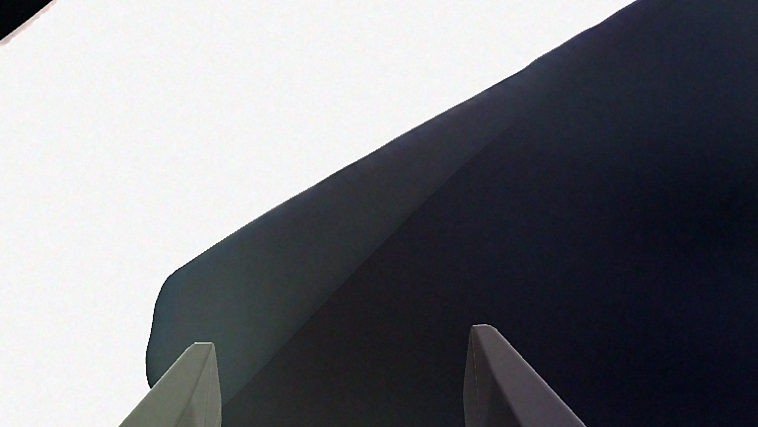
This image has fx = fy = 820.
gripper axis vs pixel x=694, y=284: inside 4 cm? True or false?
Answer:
False.
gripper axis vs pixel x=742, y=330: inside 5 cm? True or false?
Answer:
False.
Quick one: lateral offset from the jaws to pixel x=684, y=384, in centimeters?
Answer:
8.4 right
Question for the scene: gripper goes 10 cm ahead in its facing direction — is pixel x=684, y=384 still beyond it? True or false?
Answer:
False.
